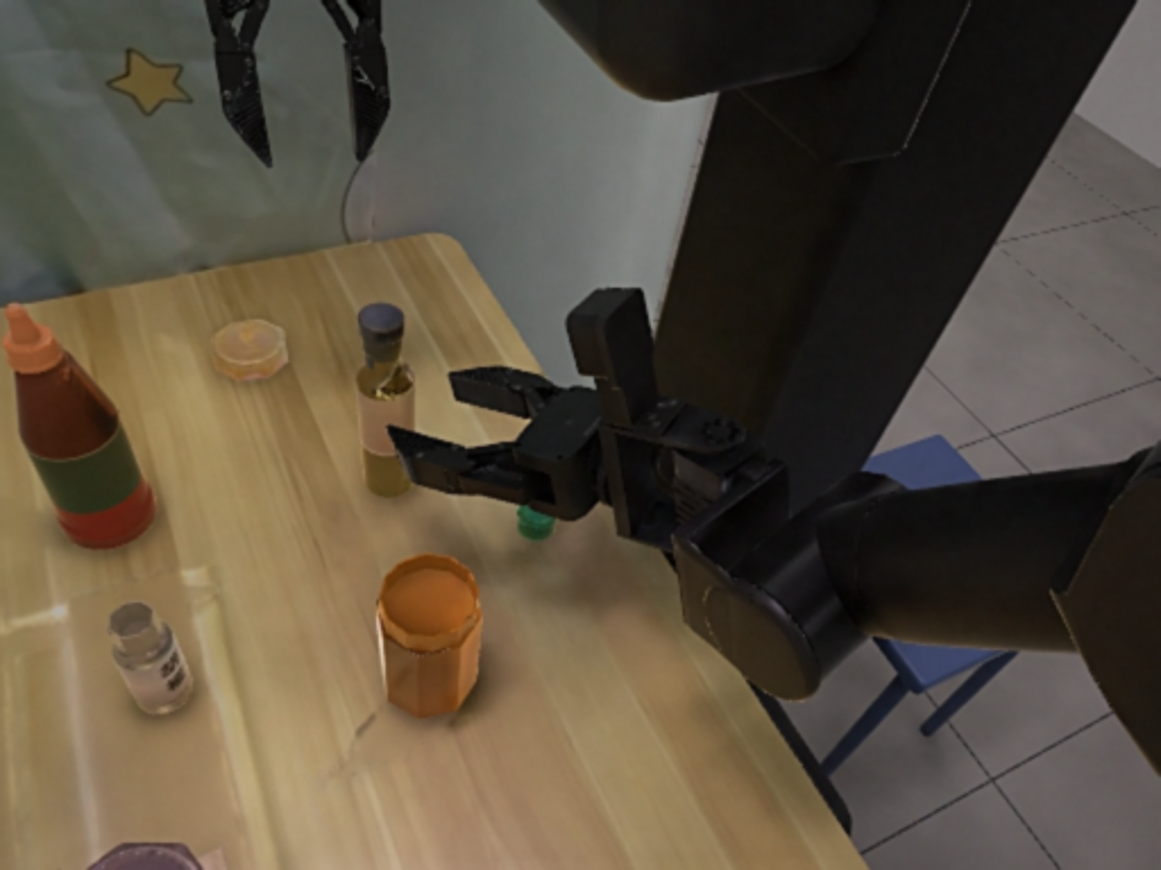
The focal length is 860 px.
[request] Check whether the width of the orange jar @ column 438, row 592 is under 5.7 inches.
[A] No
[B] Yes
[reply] B
